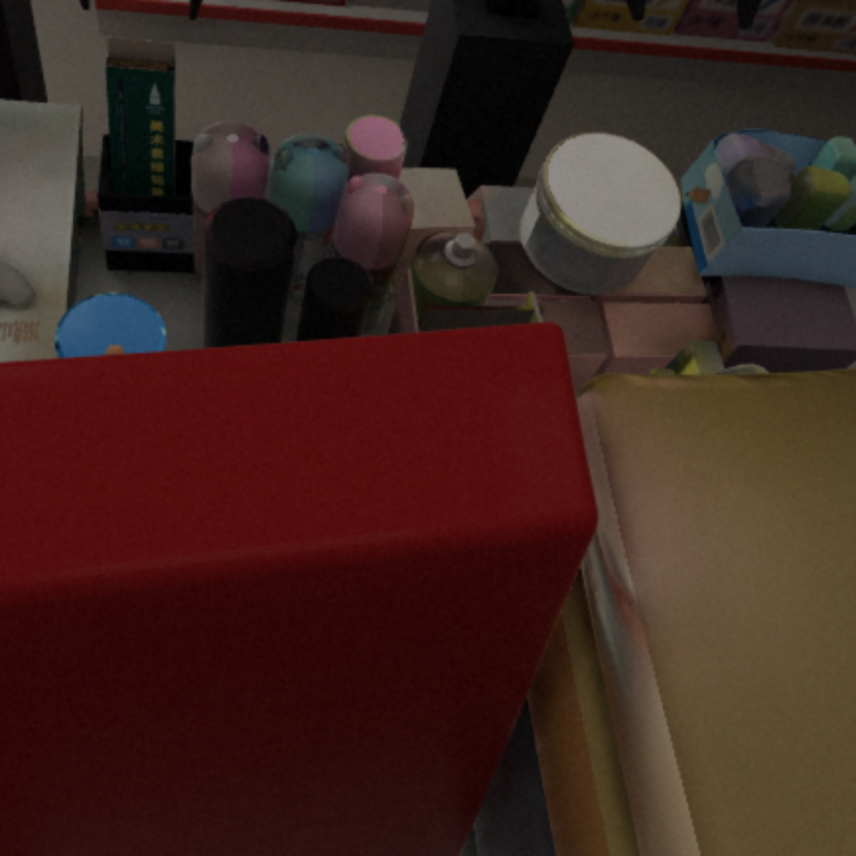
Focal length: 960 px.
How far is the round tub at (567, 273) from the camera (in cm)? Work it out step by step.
True size ≈ 10.8 cm
Edges: (521, 222), (632, 281)
Apparent size = √((632 − 521)² + (281 − 222)²) = 126 px
Distance from the camera = focal length × true size ÷ apparent size = 960 × 10.8 ÷ 126 = 82.3 cm
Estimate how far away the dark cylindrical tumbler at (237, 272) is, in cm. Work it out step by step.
True size ≈ 6.0 cm
Edges: (203, 272), (291, 274)
Apparent size = √((291 − 203)² + (274 − 272)²) = 88 px
Distance from the camera = focal length × true size ÷ apparent size = 960 × 6.0 ÷ 88 = 65.5 cm
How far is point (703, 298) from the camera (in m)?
0.86
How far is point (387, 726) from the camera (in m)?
0.46
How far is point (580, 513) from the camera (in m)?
0.39
